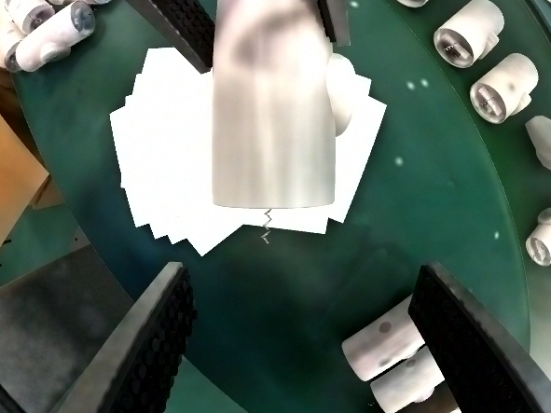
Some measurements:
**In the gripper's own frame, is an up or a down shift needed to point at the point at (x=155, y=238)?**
down

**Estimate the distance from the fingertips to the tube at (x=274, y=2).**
approx. 9.4 centimetres

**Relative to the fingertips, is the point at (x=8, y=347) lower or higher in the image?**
lower

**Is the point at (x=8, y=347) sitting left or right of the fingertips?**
left

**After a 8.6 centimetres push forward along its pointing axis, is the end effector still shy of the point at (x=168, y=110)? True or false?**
true

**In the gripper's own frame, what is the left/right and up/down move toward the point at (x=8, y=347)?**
left: 27.1 centimetres and down: 10.4 centimetres

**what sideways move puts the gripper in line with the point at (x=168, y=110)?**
left: 9.0 centimetres

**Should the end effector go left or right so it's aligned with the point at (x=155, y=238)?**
left

